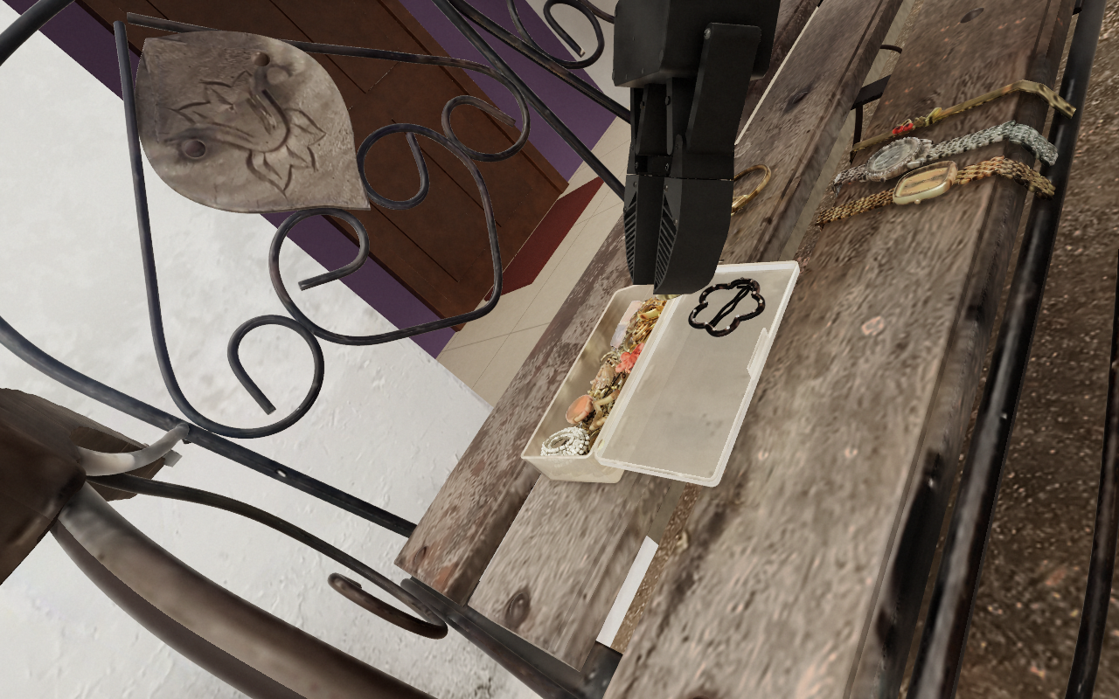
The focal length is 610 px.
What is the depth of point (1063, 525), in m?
0.597
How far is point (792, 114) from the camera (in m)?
0.527
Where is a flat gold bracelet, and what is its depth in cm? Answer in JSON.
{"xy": [901, 130], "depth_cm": 38.2}
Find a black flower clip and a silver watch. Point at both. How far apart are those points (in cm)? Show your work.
Black flower clip: at (722, 286), depth ≈ 37.7 cm
Silver watch: at (881, 171), depth ≈ 36.1 cm
Difference across the image ≈ 11.2 cm
Depth difference = 37.7 - 36.1 = 1.6 cm
Total distance = √(difference across the image² + depth difference²) = √(11.2² + 1.6²) = 11.3 cm
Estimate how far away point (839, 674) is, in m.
0.198
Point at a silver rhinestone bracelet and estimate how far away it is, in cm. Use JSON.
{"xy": [580, 446], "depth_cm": 36.8}
